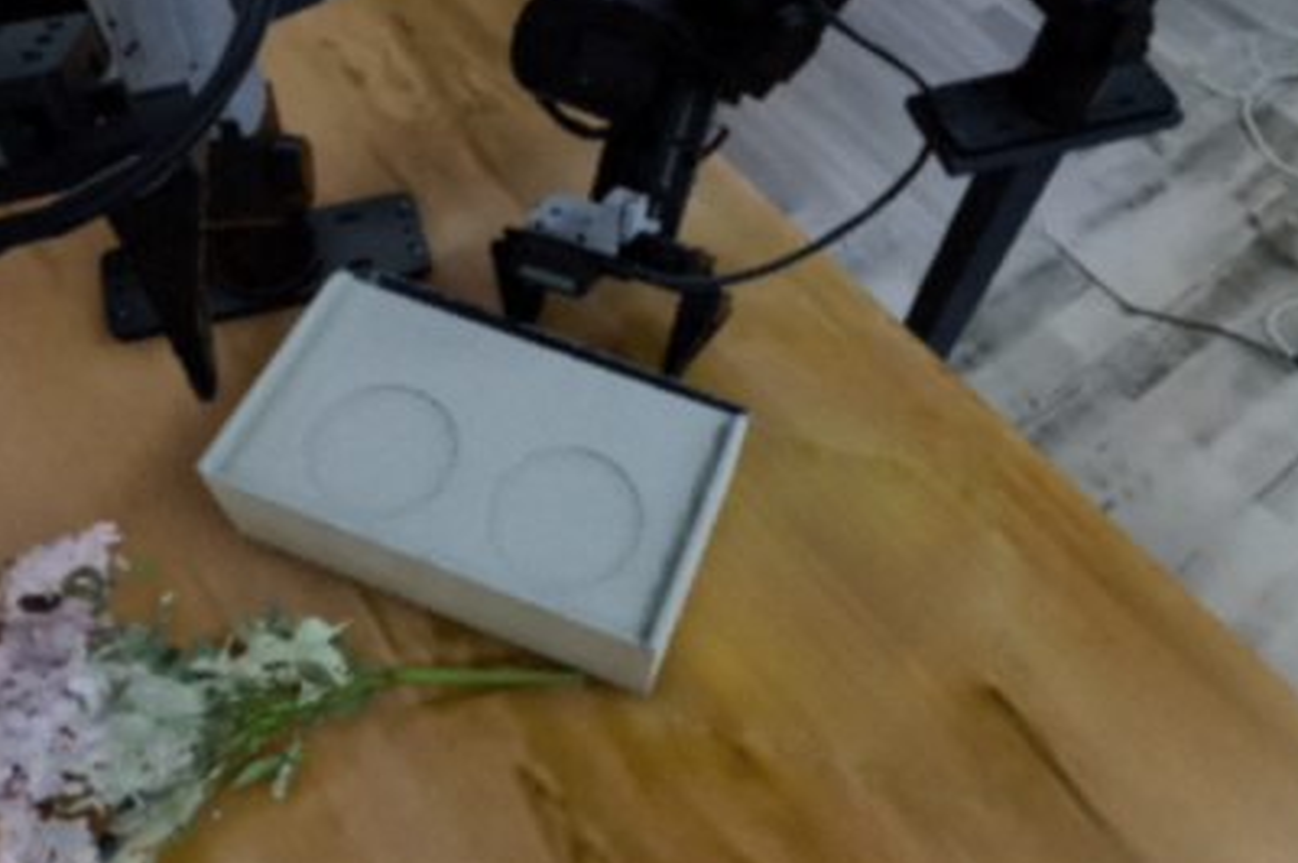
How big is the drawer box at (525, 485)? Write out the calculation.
Actual size ≈ 24.8 cm
Edge pixels: (257, 382), (700, 552)
Size in the image = √((700 - 257)² + (552 - 382)²) = 474 px
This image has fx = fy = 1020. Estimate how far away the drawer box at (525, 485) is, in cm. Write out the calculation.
Depth = focal length · actual size / size in the image = 1020 · 24.8 / 474 = 53.4 cm
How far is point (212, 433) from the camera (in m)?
0.604
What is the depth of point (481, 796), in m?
0.511
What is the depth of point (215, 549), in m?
0.567
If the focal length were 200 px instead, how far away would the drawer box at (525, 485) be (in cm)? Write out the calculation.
Depth = focal length · actual size / size in the image = 200 · 24.8 / 474 = 10.5 cm
